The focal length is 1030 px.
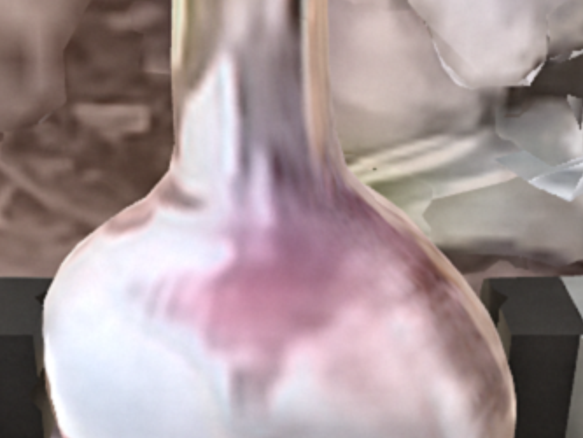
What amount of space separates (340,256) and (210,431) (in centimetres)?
2.3

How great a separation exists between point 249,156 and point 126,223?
0.071 ft

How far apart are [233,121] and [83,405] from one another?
3.8cm

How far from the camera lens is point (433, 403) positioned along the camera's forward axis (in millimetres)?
105

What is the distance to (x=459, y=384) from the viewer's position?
0.357 feet

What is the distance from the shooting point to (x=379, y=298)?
106mm

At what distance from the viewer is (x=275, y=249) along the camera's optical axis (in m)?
0.107

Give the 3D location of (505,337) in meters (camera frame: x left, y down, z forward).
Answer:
(-0.026, 0.014, 0.127)

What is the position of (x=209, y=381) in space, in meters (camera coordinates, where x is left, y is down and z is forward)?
(0.008, 0.016, 0.105)

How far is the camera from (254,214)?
106mm

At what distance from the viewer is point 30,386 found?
0.413 ft

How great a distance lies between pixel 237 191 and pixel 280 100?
1.1cm

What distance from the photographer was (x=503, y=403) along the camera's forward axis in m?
0.116

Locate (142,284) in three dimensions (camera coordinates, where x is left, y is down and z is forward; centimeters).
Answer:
(1.6, 0.7, 11.1)

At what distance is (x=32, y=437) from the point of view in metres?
0.129

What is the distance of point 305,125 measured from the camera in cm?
10.4

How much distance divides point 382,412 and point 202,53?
0.131ft

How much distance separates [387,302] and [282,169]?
0.018 metres
